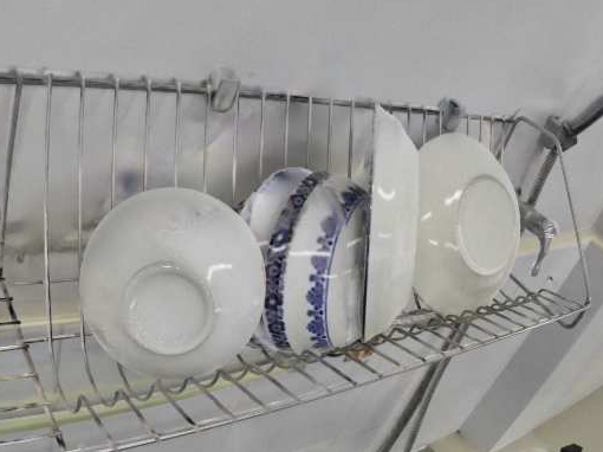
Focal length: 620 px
From this vantage point, how far off is the white bowl @ <202, 289>? Measure in cm. Number only. 37.7
Can you tell how far the wire dish rack @ <213, 92> is from the camera? Measure in cm. Number only. 47.9
Please determine whether the surface at <14, 424> is closer to the camera than the white deep plate @ <395, 207>. Answer yes or no. no
Find the depth of the surface at <601, 328>. Measure in cm. Number only. 127.0
What's farther from the viewpoint: the surface at <226, 263> or the surface at <555, 233>? surface at <555, 233>
